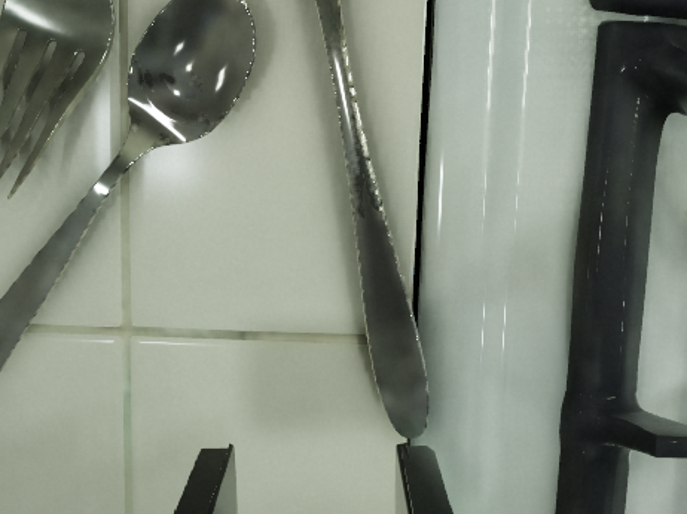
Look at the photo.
Q1. What's the depth to point column 594, row 190?
A1. 25.2 cm

Q2. Estimate the camera's range to the metallic utensil at column 411, row 418.
A2. 25.7 cm

Q3. please estimate depth for the stove grate at column 614, row 254
A3. 25.2 cm

Q4. How far are the stove grate at column 614, row 254 and point column 594, row 190 from each other?
A4. 1.8 cm

